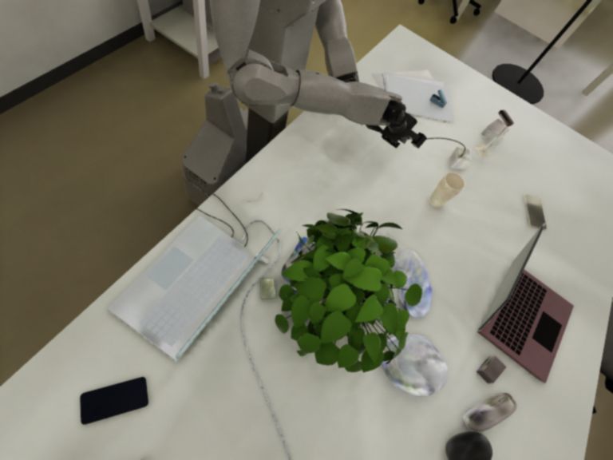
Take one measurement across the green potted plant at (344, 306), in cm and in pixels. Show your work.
Actual size ~ 40.5 cm
Edge pixels: (325, 364), (373, 221)
Size in the image = sqrt((373 - 325)**2 + (364 - 221)**2) = 151 px
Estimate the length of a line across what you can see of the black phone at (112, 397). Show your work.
Actual size ~ 7.2 cm
Edge pixels: (109, 385), (117, 415)
Size in the image = sqrt((117 - 109)**2 + (415 - 385)**2) = 31 px
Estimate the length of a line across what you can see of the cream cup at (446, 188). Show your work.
Actual size ~ 14.2 cm
Edge pixels: (431, 204), (460, 175)
Size in the image = sqrt((460 - 431)**2 + (204 - 175)**2) = 41 px
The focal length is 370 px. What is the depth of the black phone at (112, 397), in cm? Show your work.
Distance from the camera = focal length * actual size / size in the image = 370 * 7.2 / 31 = 85.9 cm
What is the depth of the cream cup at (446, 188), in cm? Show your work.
Distance from the camera = focal length * actual size / size in the image = 370 * 14.2 / 41 = 128.1 cm
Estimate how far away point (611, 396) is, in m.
1.949
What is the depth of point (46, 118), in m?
2.083
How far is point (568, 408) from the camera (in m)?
1.108
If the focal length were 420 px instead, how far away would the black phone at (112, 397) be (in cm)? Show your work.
Distance from the camera = focal length * actual size / size in the image = 420 * 7.2 / 31 = 97.5 cm
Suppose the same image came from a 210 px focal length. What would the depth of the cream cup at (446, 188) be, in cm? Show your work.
Distance from the camera = focal length * actual size / size in the image = 210 * 14.2 / 41 = 72.7 cm
